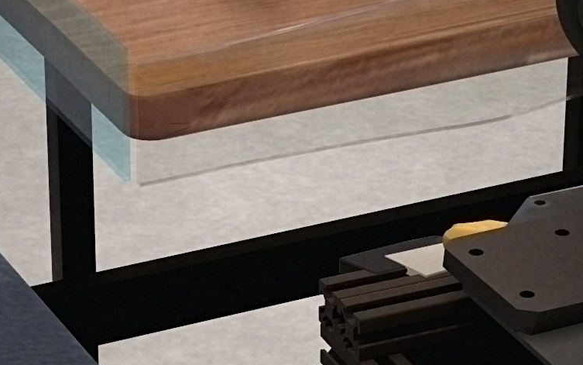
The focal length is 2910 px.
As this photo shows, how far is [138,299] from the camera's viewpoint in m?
1.710

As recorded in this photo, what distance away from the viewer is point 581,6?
3.672 ft

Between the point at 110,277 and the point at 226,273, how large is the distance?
2.84 inches

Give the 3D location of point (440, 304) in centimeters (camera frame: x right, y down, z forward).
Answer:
(6.1, 4.9, 118.1)

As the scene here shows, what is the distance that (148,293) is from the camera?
5.615ft

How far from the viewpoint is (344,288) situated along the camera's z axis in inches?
47.25

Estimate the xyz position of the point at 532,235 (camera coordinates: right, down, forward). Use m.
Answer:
(0.097, 0.021, 1.173)

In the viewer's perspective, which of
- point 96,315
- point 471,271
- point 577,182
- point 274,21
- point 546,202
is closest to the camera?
point 471,271

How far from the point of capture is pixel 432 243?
1.227m

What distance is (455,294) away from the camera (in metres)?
1.187

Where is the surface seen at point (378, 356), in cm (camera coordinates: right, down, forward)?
(3.5, 7.1, 117.8)

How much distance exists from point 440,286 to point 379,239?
0.579 m

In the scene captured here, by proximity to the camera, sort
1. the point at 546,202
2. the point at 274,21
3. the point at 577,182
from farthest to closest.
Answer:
the point at 577,182 → the point at 274,21 → the point at 546,202

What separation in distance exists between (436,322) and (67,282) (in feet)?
1.780

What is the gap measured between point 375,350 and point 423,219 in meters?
0.609

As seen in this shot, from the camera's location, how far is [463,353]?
4.013 ft

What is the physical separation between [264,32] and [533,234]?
0.625 feet

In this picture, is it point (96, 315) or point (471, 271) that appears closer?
point (471, 271)

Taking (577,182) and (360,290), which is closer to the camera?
(360,290)

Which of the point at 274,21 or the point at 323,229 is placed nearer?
the point at 274,21

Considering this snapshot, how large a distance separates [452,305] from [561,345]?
3.26 inches

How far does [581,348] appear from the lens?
3.635 feet

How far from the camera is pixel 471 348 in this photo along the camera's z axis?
4.027 ft
